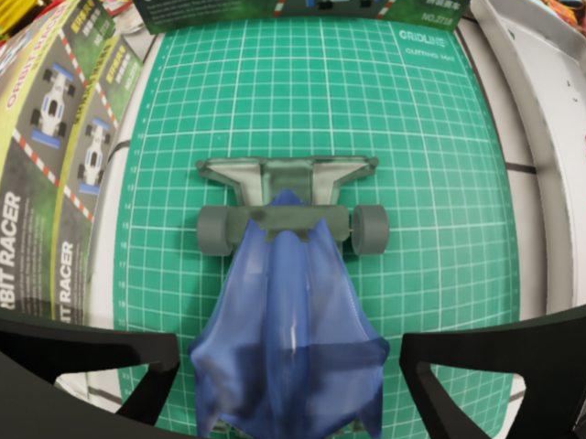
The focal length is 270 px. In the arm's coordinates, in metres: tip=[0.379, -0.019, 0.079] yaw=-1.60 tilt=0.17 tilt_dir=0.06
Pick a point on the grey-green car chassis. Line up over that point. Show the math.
Grey-green car chassis: pixel (253, 197)
Where the gripper would land: (289, 349)
Error right in the image ≈ -0.016 m
Error up in the image ≈ 0.064 m
Image right, in the arm's axes = (cos(yaw), sin(yaw)) = (cos(-1.60), sin(-1.60)) = (-0.029, -1.000)
Image up, in the arm's axes = (-sin(yaw), cos(yaw)) = (1.000, -0.029)
Move = error right * image right + error up * image up = -0.016 * (-0.029, -1.000) + 0.064 * (1.000, -0.029) = (0.064, 0.014) m
New position = tip + move = (0.379, -0.019) + (0.064, 0.014) = (0.443, -0.005) m
Distance to move = sqrt(0.064^2 + 0.014^2) = 0.066 m
Lined up before moving (within 0.02 m)? 0.066 >= 0.02, so no
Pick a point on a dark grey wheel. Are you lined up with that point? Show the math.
Dark grey wheel: pixel (366, 225)
Where the gripper would land: (289, 349)
Error right in the image ≈ 0.029 m
Error up in the image ≈ 0.049 m
Image right, in the arm's axes = (cos(yaw), sin(yaw)) = (cos(-1.60), sin(-1.60)) = (-0.029, -1.000)
Image up, in the arm's axes = (-sin(yaw), cos(yaw)) = (1.000, -0.029)
Move = error right * image right + error up * image up = 0.029 * (-0.029, -1.000) + 0.049 * (1.000, -0.029) = (0.048, -0.030) m
New position = tip + move = (0.379, -0.019) + (0.048, -0.030) = (0.427, -0.049) m
Distance to move = sqrt(0.048^2 + (-0.030)^2) = 0.057 m
Lined up (within 0.02 m)? 0.057 >= 0.02, so no
